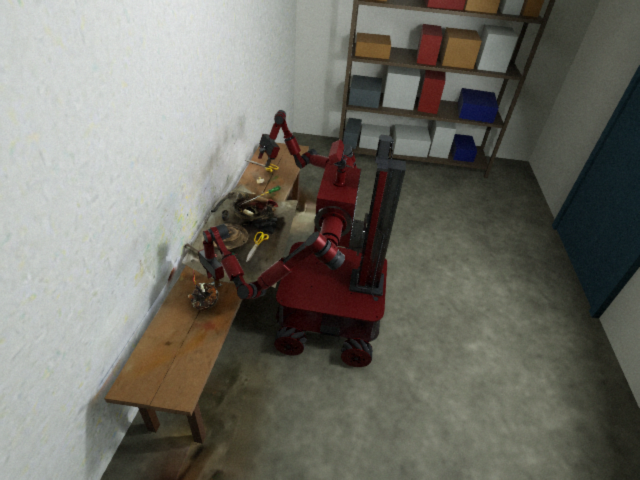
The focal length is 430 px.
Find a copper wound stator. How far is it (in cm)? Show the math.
Position in the image: (204, 291)
Opposite edges: (192, 303), (206, 284)
Size in pixels = √((206 - 192)² + (303 - 284)²) = 24 px
Actual size ≈ 11.4 cm
Depth = focal length × actual size / size in pixels = 430 × 11.4 / 24 = 204.2 cm
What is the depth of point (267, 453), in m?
2.088
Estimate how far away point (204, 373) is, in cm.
182.1
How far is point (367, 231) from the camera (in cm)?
216.8
